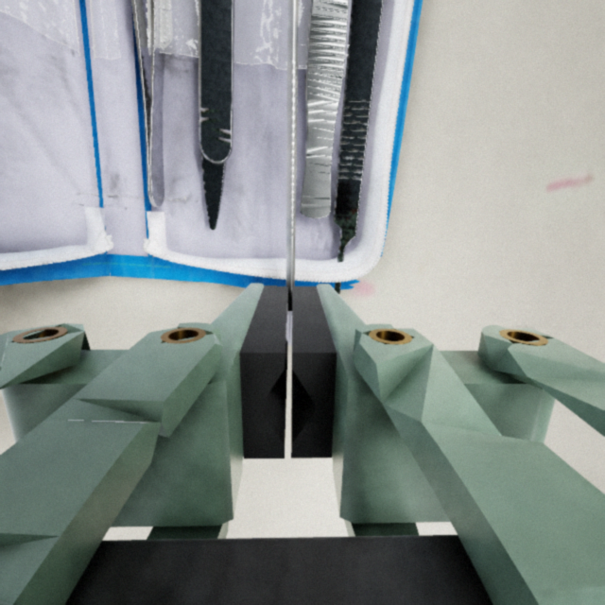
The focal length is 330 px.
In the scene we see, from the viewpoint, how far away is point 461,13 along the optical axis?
0.099 meters

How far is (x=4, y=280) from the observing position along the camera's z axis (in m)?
0.097

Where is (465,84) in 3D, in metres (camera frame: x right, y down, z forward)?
(0.052, -0.070, 0.105)

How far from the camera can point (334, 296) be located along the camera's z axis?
8.7 centimetres

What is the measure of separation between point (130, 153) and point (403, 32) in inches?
3.55

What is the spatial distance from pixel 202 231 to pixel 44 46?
0.204 feet

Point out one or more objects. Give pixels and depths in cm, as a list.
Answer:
- straight tweezers (155, 77): 9.3 cm
- dissecting needle (294, 79): 8.4 cm

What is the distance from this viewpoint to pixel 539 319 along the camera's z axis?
0.128 meters

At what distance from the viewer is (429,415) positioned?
0.029 m

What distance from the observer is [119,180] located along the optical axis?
0.106m

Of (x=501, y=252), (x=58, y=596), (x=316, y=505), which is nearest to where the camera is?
(x=58, y=596)

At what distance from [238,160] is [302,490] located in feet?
0.457

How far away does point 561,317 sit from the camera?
0.128m

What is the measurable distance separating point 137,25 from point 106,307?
3.49 inches

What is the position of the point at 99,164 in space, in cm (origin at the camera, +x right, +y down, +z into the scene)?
(-6.6, -4.5, 10.6)

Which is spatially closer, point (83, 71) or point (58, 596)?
point (58, 596)

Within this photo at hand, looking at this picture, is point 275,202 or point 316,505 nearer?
point 275,202

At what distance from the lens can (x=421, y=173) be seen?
112 millimetres
